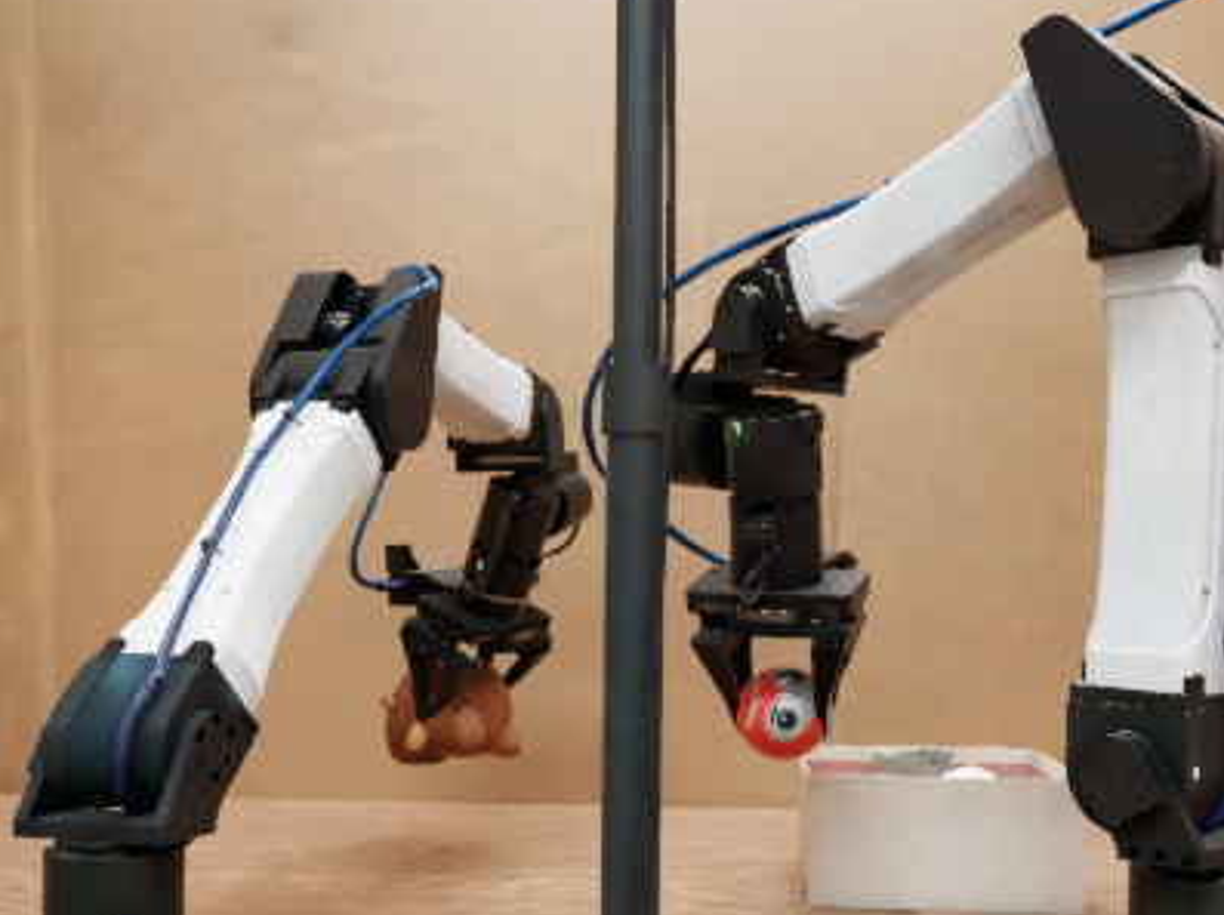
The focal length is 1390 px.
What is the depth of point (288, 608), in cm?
74.6
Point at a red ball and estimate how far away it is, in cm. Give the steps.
Position in the image: (784, 719)
Endpoints: (768, 668), (786, 760)
Apparent span = √((786 - 768)² + (760 - 668)²) = 94 px
Real span ≈ 5.7 cm
Depth = focal length · real span / apparent span = 1390 · 5.7 / 94 = 84.3 cm
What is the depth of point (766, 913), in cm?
93.4
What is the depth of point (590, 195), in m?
1.410
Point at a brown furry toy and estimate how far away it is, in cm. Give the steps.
Position in the image: (448, 734)
Endpoints: (385, 723), (511, 706)
Apparent span = √((511 - 385)² + (723 - 706)²) = 127 px
Real span ≈ 10.7 cm
Depth = focal length · real span / apparent span = 1390 · 10.7 / 127 = 117.1 cm
